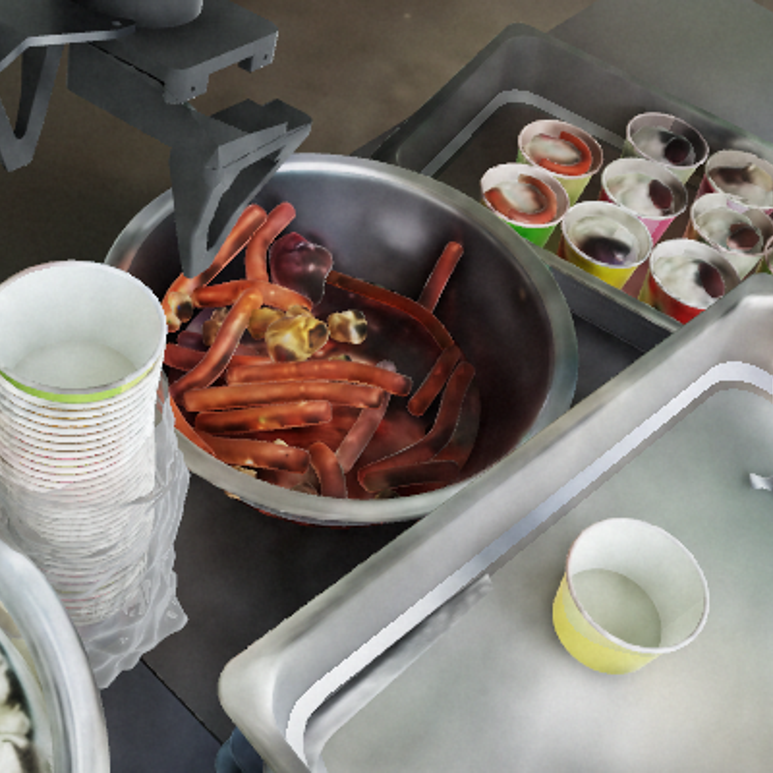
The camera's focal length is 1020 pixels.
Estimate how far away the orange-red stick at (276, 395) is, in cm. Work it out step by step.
Actual size: about 15.1 cm
Opposite edges: (183, 396), (384, 394)
Size in pixels = sqrt((384 - 183)^2 + (396 - 394)^2) = 201 px
Distance = focal length * actual size / size in pixels = 1020 * 15.1 / 201 = 76.6 cm
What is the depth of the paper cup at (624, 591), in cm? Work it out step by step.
Actual size: about 9.6 cm
Opposite edges: (554, 627), (693, 557)
Size in pixels = sqrt((693 - 554)^2 + (627 - 557)^2) = 156 px
Distance = focal length * actual size / size in pixels = 1020 * 9.6 / 156 = 62.8 cm
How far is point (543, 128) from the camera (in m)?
1.064
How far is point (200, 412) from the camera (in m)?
0.813
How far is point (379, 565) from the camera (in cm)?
58.3
